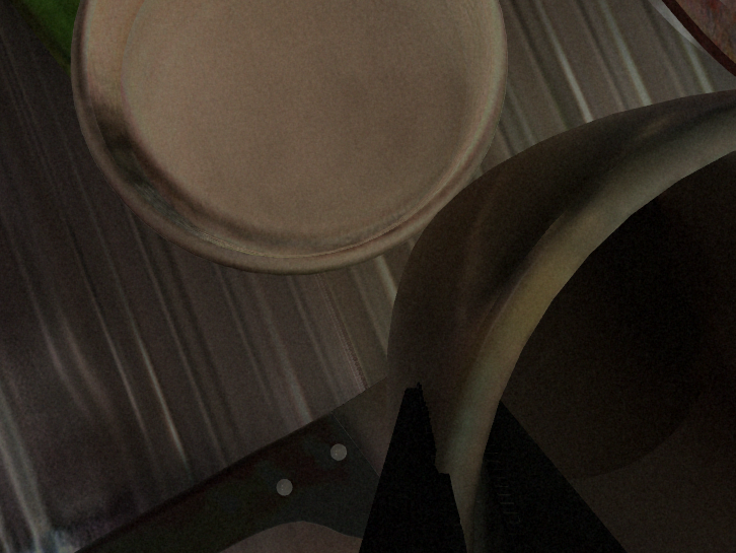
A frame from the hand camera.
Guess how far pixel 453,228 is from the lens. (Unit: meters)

Depth: 0.097 meters.

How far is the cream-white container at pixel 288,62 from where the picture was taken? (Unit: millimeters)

Maybe 240 millimeters.

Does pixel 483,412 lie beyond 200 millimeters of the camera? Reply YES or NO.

NO.

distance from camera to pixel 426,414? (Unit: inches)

It's roughly 2.9 inches from the lens.

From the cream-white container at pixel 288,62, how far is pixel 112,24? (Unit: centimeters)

Somewhere around 4.9 centimeters.

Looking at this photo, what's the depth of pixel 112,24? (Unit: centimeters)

The camera is 22.7 centimeters from pixel 112,24.

